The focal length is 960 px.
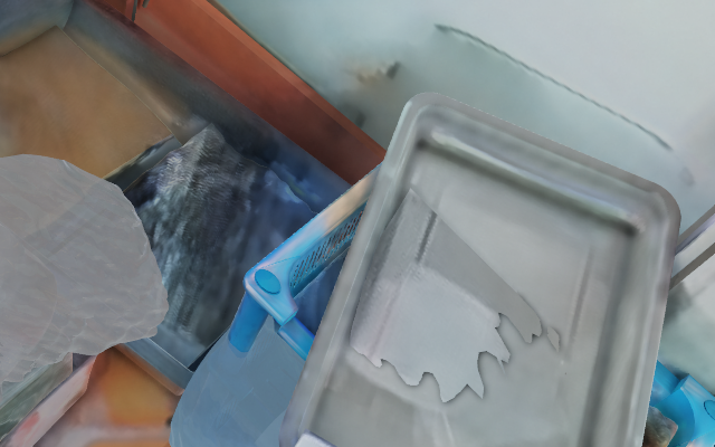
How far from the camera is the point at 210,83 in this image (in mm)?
984

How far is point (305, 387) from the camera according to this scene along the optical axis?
0.56 m

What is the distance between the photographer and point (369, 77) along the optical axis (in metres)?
0.90

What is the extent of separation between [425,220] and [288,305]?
124 mm

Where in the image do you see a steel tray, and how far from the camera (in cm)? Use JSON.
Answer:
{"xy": [610, 236], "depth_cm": 71.2}

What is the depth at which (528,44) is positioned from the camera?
0.77 metres

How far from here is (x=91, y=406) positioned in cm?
87.3

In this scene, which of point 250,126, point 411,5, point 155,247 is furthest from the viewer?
point 250,126

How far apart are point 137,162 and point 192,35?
15.0 centimetres

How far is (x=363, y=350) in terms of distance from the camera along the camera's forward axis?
2.051ft

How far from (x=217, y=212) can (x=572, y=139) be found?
0.35m

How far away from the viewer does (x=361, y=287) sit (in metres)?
0.64

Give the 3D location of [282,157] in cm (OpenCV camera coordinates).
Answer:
(-7.7, -6.8, 97.8)

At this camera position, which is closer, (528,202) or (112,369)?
(528,202)

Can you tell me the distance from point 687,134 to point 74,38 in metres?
0.65

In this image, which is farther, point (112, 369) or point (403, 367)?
point (112, 369)

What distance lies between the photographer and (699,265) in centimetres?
62.5

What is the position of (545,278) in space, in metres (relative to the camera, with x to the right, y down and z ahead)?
(0.134, 0.039, 0.682)
